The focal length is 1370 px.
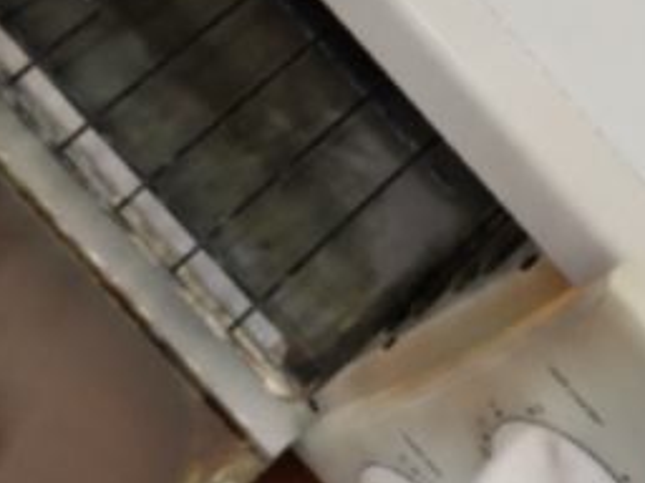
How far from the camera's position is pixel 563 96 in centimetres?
22.8

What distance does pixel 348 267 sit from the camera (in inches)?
15.81

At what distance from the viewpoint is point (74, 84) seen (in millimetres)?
391

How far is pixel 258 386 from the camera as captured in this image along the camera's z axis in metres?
0.379

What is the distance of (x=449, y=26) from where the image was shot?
224mm

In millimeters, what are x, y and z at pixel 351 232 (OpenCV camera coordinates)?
(9, -3, 405)

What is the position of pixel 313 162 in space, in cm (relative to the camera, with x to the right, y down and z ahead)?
(-0.3, -2.3, 40.7)

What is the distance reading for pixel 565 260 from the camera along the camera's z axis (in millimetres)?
235

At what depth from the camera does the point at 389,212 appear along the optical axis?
411mm

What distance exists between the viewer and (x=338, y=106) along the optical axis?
415 millimetres

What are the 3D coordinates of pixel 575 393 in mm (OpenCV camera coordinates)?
(46, 28, 251)

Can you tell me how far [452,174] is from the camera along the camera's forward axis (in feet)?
1.381
